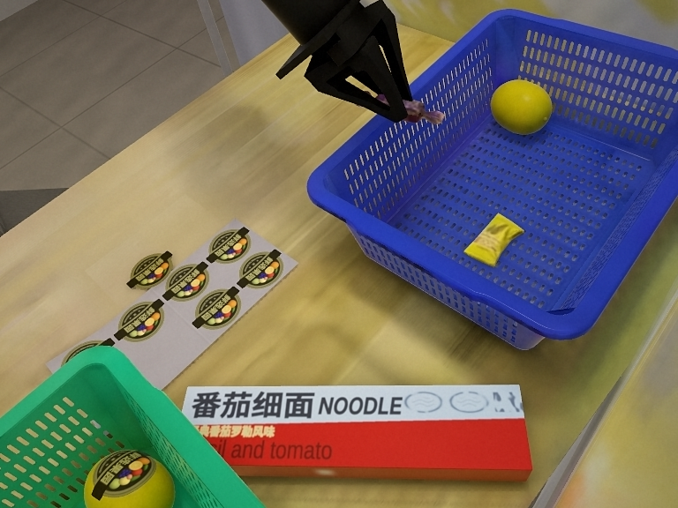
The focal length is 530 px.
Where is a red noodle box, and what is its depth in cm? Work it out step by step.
Pixel: (439, 425)
Opposite edges: (357, 385), (357, 477)
Span in pixels = 477 − 385 = 92 px
Real span ≈ 7.0 cm
Depth = focal length × real span / span in pixels = 530 × 7.0 / 92 = 40.3 cm
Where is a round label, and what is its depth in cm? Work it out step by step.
Pixel: (154, 276)
Opposite edges: (128, 286), (170, 258)
Span in pixels = √((170 − 128)² + (286 − 258)²) = 50 px
Real span ≈ 5.3 cm
Depth = focal length × real span / span in pixels = 530 × 5.3 / 50 = 56.2 cm
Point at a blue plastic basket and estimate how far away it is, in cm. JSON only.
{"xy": [598, 200], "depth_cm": 55.3}
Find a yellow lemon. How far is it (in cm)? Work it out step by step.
Pixel: (513, 108)
Opposite edges: (493, 93), (548, 120)
Span in pixels = √((548 − 493)² + (120 − 93)²) = 61 px
Real span ≈ 6.9 cm
Depth = focal length × real span / span in pixels = 530 × 6.9 / 61 = 60.0 cm
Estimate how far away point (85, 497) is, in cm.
39.4
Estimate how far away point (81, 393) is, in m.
0.401
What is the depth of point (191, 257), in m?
0.584
